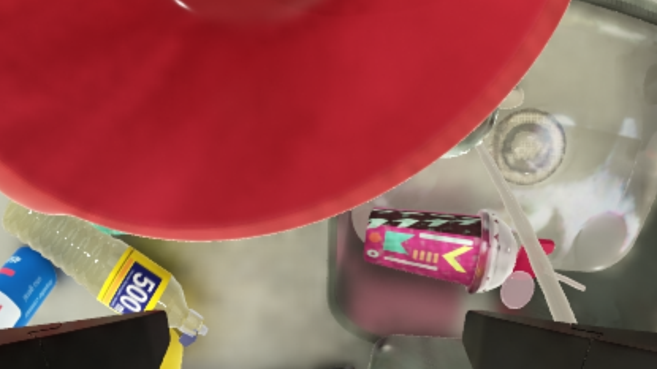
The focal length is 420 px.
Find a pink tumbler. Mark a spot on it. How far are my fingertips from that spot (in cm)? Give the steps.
Where the fingertips would meet: pixel (315, 325), depth ≈ 11.5 cm
Pink tumbler: pixel (439, 243), depth ≈ 40.4 cm
Forward = object depth - fingertip depth = 40.4 - 11.5 = 28.9 cm
Right of the fingertips ≈ 11.9 cm
Down from the fingertips ≈ -2.6 cm
Total distance = sqrt(forward^2 + right^2 + down^2) = sqrt(28.9^2 + 11.9^2 + (-2.6)^2) = 31.4 cm
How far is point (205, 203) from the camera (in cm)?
16.1
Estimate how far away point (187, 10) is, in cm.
22.4
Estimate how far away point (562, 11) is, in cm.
8.7
